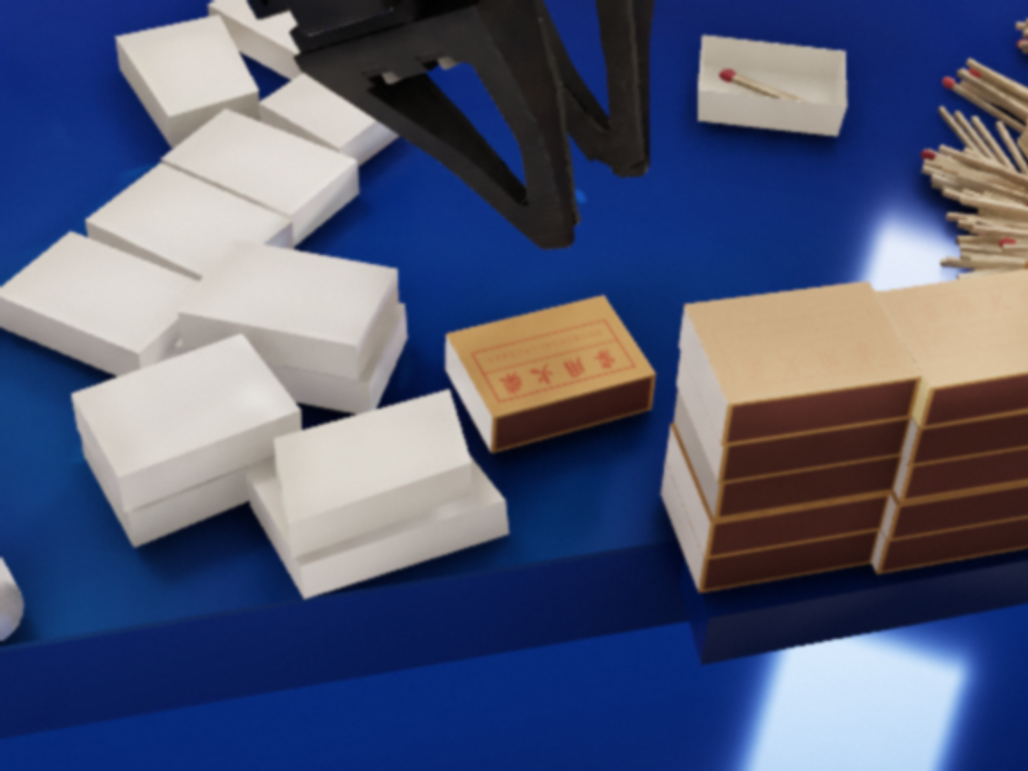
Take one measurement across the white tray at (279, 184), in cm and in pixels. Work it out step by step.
Physical size ≈ 5.2 cm
Opposite edges: (202, 126), (337, 210)
Apparent size = sqrt((337 - 202)^2 + (210 - 126)^2) = 159 px
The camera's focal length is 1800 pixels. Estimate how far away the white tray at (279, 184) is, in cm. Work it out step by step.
Distance from the camera = focal length * physical size / apparent size = 1800 * 5.2 / 159 = 58.9 cm
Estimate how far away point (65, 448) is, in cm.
48.7
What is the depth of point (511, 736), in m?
1.132
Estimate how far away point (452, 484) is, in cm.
46.4
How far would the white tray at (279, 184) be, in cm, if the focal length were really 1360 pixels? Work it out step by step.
Distance from the camera = focal length * physical size / apparent size = 1360 * 5.2 / 159 = 44.5 cm
